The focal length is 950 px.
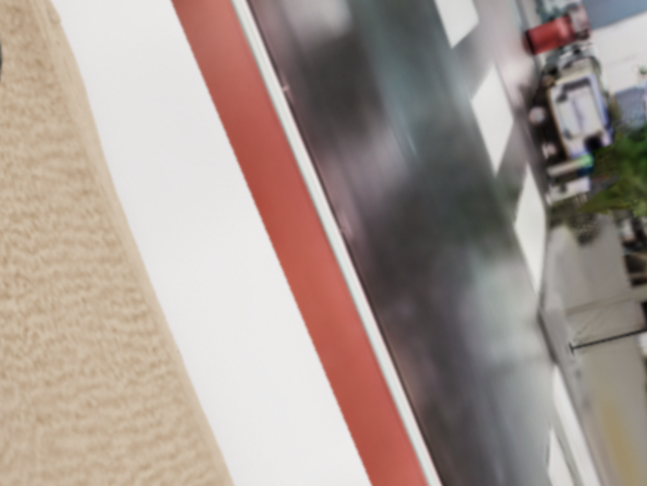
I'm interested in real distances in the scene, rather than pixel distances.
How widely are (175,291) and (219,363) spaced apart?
0.161 ft

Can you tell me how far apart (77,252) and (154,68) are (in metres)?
0.168

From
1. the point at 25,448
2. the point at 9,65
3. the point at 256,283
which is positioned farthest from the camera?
the point at 256,283

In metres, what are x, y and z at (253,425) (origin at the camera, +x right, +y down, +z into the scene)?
(-0.039, 0.101, 0.525)

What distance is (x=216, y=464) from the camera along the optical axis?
454 mm

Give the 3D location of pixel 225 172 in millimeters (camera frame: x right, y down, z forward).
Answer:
(-60, -43, 587)

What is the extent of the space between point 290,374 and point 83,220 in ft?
0.692

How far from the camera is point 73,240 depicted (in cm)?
40.8

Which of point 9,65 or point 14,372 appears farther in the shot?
point 9,65

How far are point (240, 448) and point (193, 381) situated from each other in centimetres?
5.1

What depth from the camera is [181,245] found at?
51.0 cm

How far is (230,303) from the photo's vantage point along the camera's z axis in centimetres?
54.2

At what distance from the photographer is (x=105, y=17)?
20.00 inches

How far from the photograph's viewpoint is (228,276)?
550mm

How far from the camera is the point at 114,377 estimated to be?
0.405 m

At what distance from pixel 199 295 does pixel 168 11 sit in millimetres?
182

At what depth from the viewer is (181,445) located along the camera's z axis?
432mm

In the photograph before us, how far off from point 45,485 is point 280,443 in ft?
0.714

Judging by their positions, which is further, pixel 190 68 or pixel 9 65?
pixel 190 68

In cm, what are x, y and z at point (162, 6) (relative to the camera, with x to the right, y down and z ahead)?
(-9.6, -14.0, 57.3)

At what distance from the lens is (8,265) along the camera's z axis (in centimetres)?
36.4

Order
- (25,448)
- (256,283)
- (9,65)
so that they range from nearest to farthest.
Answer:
(25,448), (9,65), (256,283)
